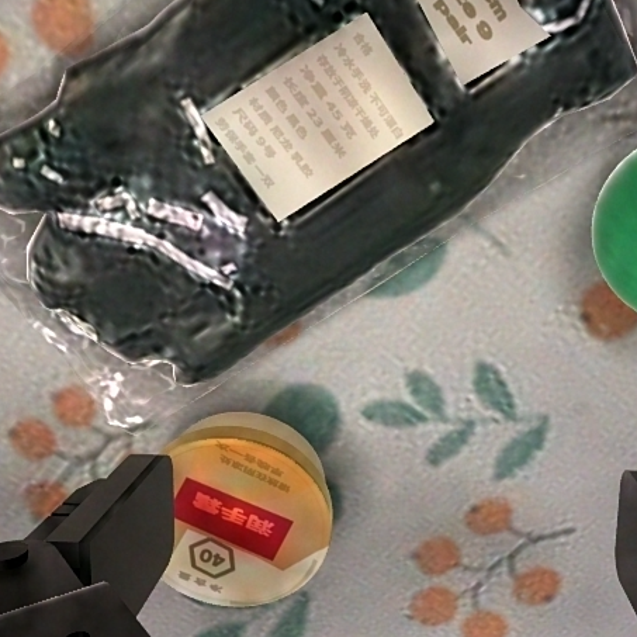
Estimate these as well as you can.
The alignment correction needed for the surface at [73, 111] in the gripper frame is 10.4 cm to the left and 8.3 cm up.
In the pointing direction, the distance still to close between the jaws and the surface at [73, 111] is 10.1 cm.
The hand-frame displacement from the fingertips to the surface at [220, 509] is 6.6 cm to the left, 5.8 cm down and 11.5 cm forward.
